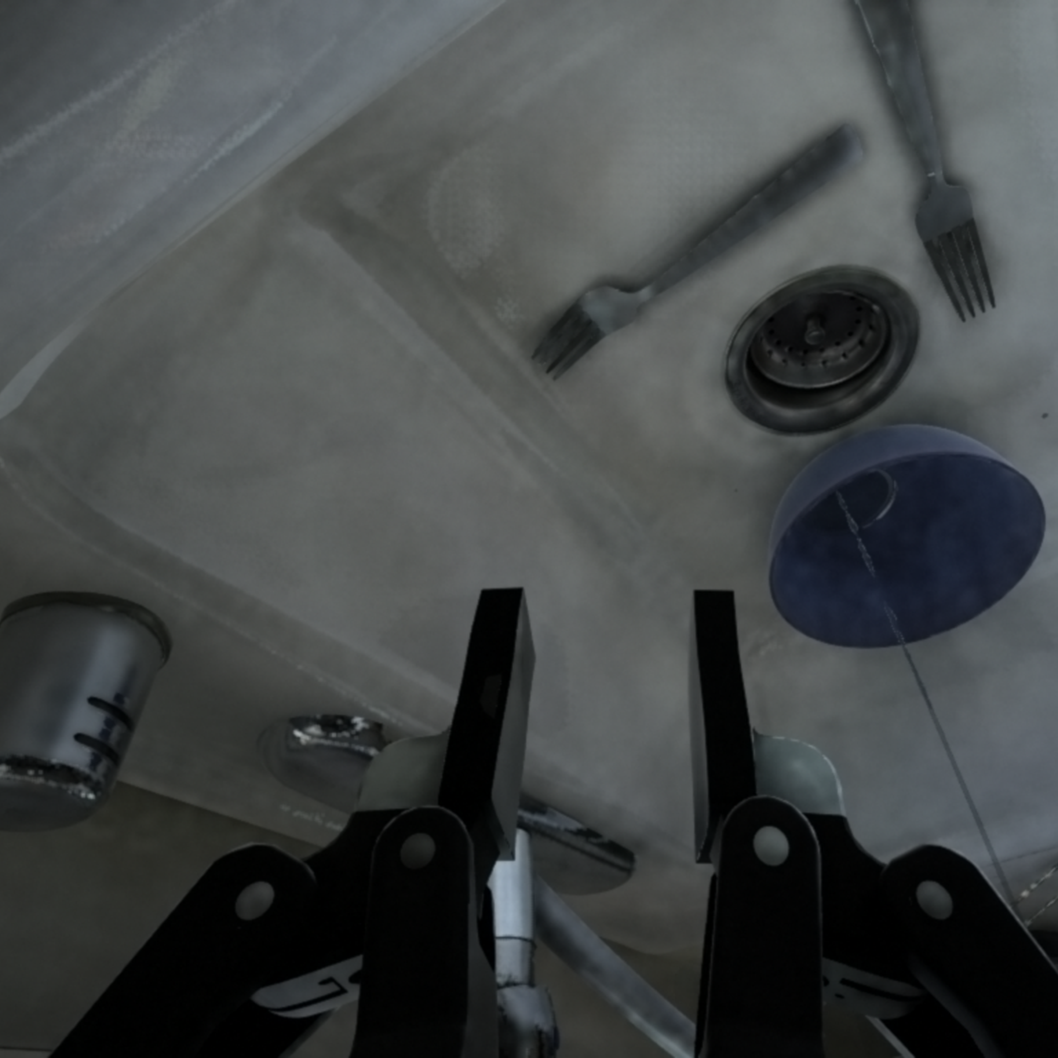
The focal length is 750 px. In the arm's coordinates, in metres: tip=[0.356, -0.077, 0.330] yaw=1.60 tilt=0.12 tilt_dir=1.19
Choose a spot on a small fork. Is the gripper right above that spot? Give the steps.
Small fork: at (620, 306)
Where the gripper would land: (547, 96)
Gap right in the image ≈ 0.029 m
Gap up in the image ≈ -0.098 m
Image right, in the arm's axes = (cos(yaw), sin(yaw)) = (cos(1.60), sin(1.60)) = (-0.029, 1.000)
Image up, in the arm's axes = (-sin(yaw), cos(yaw)) = (-1.000, -0.029)
Move = gap right · image right + gap up · image up = 0.029 · (-0.029, 1.000) + (-0.098) · (-1.000, -0.029) = (0.097, 0.032) m
New position = tip + move = (0.356, -0.077) + (0.097, 0.032) = (0.453, -0.045) m
Length of the move = √(0.097² + 0.032²) = 0.102 m
Lined up (within 0.02 m)? 0.102 ≥ 0.02, so no
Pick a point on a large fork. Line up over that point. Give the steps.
Large fork: at (944, 207)
Where the gripper would land: (547, 96)
Gap right in the image ≈ 0.190 m
Gap up in the image ≈ -0.058 m
Image right, in the arm's axes = (cos(yaw), sin(yaw)) = (cos(1.60), sin(1.60)) = (-0.029, 1.000)
Image up, in the arm's axes = (-sin(yaw), cos(yaw)) = (-1.000, -0.029)
Move = gap right · image right + gap up · image up = 0.190 · (-0.029, 1.000) + (-0.058) · (-1.000, -0.029) = (0.052, 0.192) m
New position = tip + move = (0.356, -0.077) + (0.052, 0.192) = (0.408, 0.115) m
Length of the move = √(0.052² + 0.192²) = 0.199 m
Lined up to begin with (within 0.02 m)? 0.199 ≥ 0.02, so no
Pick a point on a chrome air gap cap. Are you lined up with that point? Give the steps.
Chrome air gap cap: at (4, 769)
Where the gripper would land: (547, 96)
Gap right in the image ≈ -0.151 m
Gap up in the image ≈ -0.072 m
Image right, in the arm's axes = (cos(yaw), sin(yaw)) = (cos(1.60), sin(1.60)) = (-0.029, 1.000)
Image up, in the arm's axes = (-sin(yaw), cos(yaw)) = (-1.000, -0.029)
Move = gap right · image right + gap up · image up = -0.151 · (-0.029, 1.000) + (-0.072) · (-1.000, -0.029) = (0.076, -0.149) m
New position = tip + move = (0.356, -0.077) + (0.076, -0.149) = (0.432, -0.226) m
Length of the move = √(0.076² + (-0.149)²) = 0.167 m
Lined up (within 0.02 m)? 0.167 ≥ 0.02, so no
